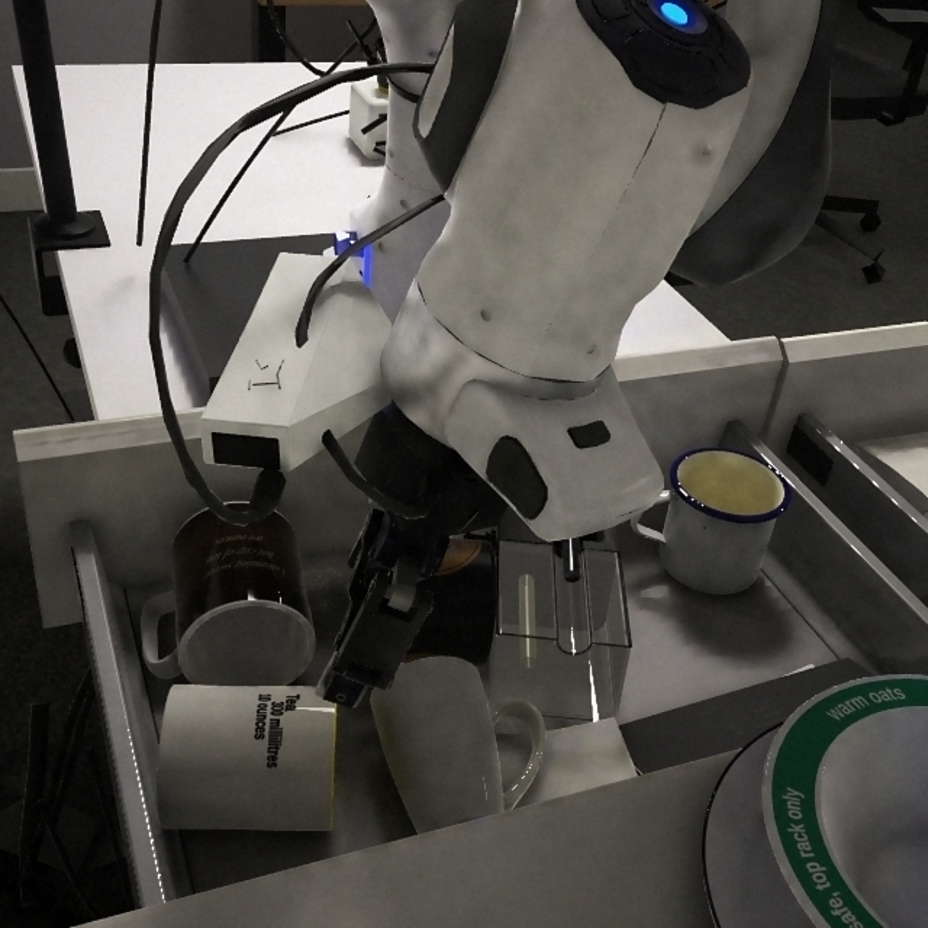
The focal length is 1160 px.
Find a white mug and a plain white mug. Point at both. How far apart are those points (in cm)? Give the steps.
White mug: at (213, 763), depth ≈ 63.5 cm
Plain white mug: at (458, 744), depth ≈ 67.1 cm
Offset across the image ≈ 13.4 cm
Depth offset = 67.1 − 63.5 = 3.6 cm
Straight-line distance = √(offset across the image² + depth offset²) = √(13.4² + 3.6²) = 13.9 cm
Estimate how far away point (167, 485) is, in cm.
80.1
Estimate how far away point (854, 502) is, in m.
0.94
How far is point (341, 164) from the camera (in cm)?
140.8
